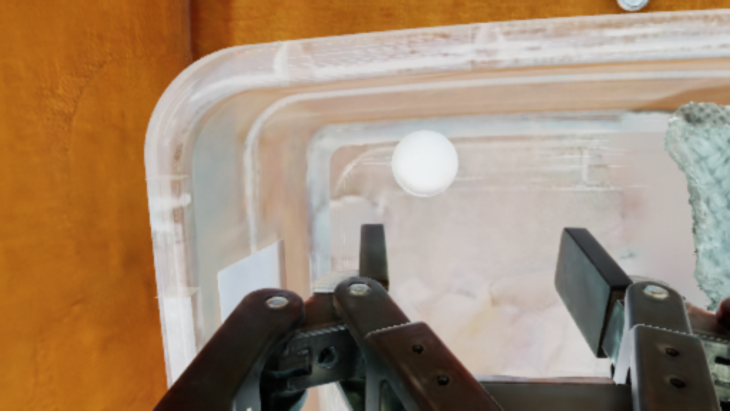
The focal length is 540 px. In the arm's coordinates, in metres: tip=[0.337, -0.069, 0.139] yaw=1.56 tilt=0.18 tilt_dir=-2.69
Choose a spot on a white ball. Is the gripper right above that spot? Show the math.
White ball: at (417, 156)
Spot straight below the gripper: (445, 184)
Error right in the picture ≈ -0.016 m
Error up in the picture ≈ 0.016 m
Picture right, in the arm's axes = (cos(yaw), sin(yaw)) = (cos(1.56), sin(1.56)) = (0.011, 1.000)
Picture up, in the arm's axes = (-sin(yaw), cos(yaw)) = (-1.000, 0.011)
Move = error right × picture right + error up × picture up = -0.016 × (0.011, 1.000) + 0.016 × (-1.000, 0.011) = (-0.016, -0.016) m
New position = tip + move = (0.337, -0.069) + (-0.016, -0.016) = (0.321, -0.085) m
Distance to move = √((-0.016)² + (-0.016)²) = 0.023 m
Lined up (within 0.02 m)? 0.023 ≥ 0.02, so no
